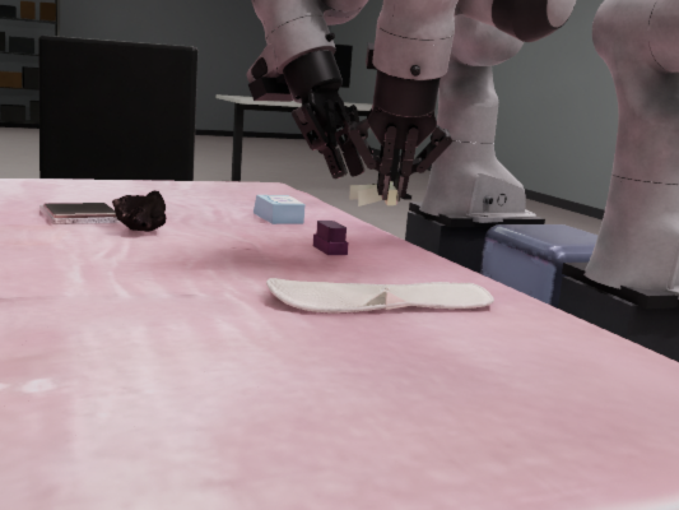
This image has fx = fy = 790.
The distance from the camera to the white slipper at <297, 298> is 86.0 centimeters.
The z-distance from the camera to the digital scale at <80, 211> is 123.3 centimeters.
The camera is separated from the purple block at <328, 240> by 113.6 centimeters.
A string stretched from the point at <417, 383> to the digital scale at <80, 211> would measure 74.8 centimeters.
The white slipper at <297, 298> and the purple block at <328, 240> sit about 28.6 centimeters from each other.
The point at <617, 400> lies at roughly 67.8 centimeters from the camera.
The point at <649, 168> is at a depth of 100.5 centimeters.
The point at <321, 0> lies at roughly 111.8 centimeters from the camera.
